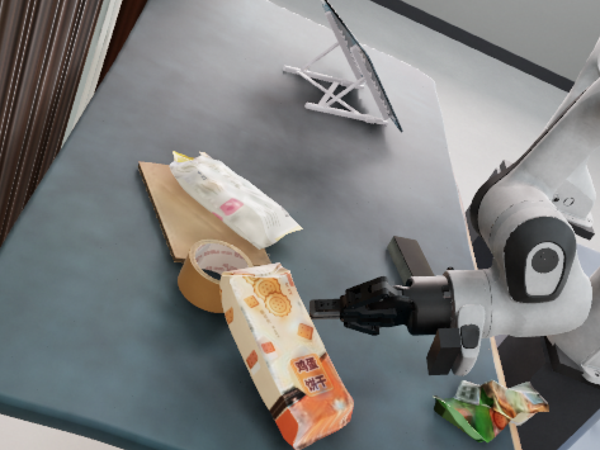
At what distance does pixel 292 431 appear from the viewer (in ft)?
2.773

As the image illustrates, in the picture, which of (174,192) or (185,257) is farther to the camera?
(174,192)

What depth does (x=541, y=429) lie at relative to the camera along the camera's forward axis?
1.310 metres

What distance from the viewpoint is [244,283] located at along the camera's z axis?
923 millimetres

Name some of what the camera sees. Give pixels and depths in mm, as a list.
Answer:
- white board [343,28]: 1558 mm
- black block [405,257]: 1236 mm
- white folding stand [357,115]: 1622 mm

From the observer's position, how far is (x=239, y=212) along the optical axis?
111.9 cm

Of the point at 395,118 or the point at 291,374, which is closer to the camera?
the point at 291,374

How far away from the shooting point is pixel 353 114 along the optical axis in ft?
5.304

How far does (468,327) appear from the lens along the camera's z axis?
0.920 m

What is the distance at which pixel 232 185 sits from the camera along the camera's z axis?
1.160 metres

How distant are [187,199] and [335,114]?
0.558 meters

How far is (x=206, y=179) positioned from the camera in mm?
1143

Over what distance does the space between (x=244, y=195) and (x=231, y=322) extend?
0.949 feet

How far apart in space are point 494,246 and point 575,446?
3.379 ft

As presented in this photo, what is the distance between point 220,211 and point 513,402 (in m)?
0.495

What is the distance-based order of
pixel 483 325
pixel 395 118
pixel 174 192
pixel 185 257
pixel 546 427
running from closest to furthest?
pixel 483 325 < pixel 185 257 < pixel 174 192 < pixel 546 427 < pixel 395 118

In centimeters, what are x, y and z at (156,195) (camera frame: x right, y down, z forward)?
(-20.8, -4.2, 111.1)

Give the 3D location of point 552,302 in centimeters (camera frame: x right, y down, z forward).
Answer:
(30.9, 9.5, 93.3)
